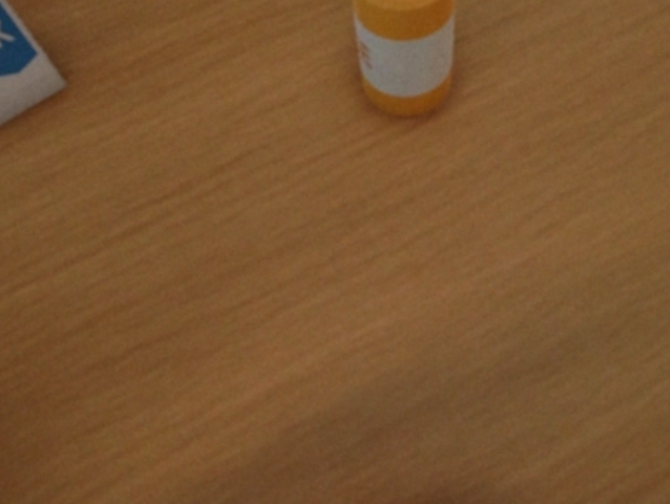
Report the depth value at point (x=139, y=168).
Approx. 32.6cm

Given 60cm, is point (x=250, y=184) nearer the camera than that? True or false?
True

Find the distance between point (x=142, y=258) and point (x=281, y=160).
Approx. 7.6cm

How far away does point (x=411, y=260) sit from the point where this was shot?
Approx. 28.8cm

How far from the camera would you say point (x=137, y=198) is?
Approx. 31.9cm

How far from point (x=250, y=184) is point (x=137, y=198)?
Approx. 5.1cm

